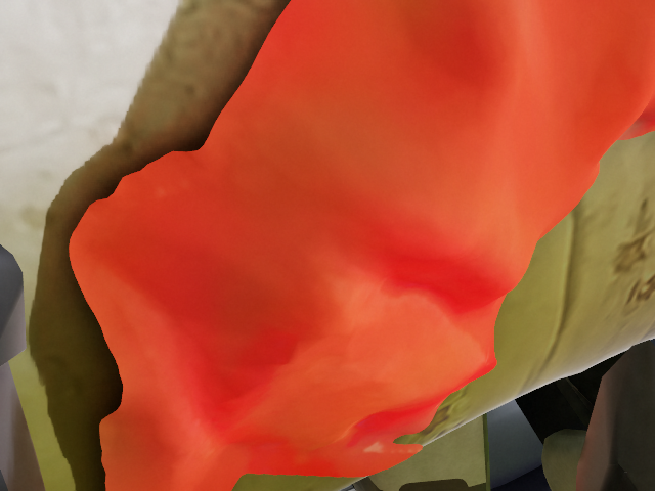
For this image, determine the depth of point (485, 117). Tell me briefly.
It's roughly 0.141 meters from the lens.
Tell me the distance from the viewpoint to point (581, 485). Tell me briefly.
0.080 meters from the camera.
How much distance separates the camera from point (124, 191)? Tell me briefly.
I'd say 0.141 meters.
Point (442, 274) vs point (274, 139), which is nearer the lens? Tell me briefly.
Going with point (274, 139).
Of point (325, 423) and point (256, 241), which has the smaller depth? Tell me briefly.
It looks like point (256, 241) is nearer.
